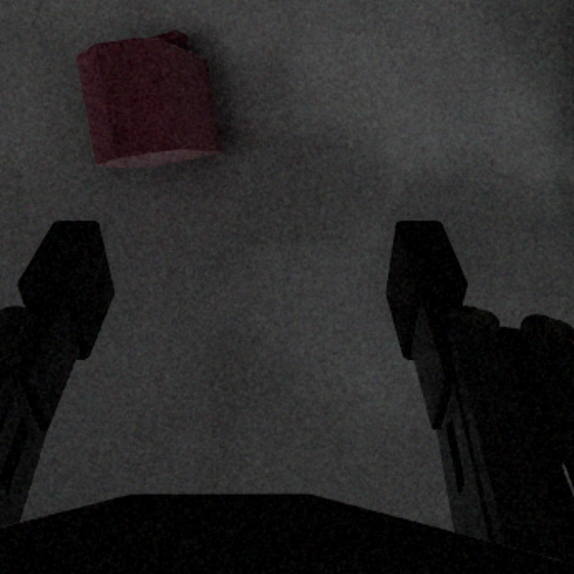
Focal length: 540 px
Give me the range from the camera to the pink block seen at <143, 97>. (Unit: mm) Approximately 127 millimeters.
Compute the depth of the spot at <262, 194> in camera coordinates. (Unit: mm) It's about 160 millimeters away.
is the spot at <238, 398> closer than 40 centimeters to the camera Yes
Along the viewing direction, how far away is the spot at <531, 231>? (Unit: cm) Close to 14.1 centimeters.
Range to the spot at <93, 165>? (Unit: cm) 17.5 centimeters.
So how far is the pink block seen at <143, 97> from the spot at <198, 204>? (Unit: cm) Close to 4.6 centimeters.
